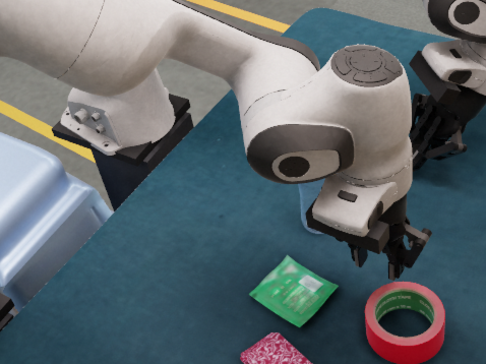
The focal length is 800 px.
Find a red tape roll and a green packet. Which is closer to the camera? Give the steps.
Red tape roll: pixel (405, 349), depth ≈ 102.0 cm
Green packet: pixel (281, 289), depth ≈ 116.1 cm
Depths: 102.0 < 116.1
Closer to the camera: red tape roll
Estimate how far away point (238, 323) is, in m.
1.144
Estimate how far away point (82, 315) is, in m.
1.210
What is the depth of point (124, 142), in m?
1.427
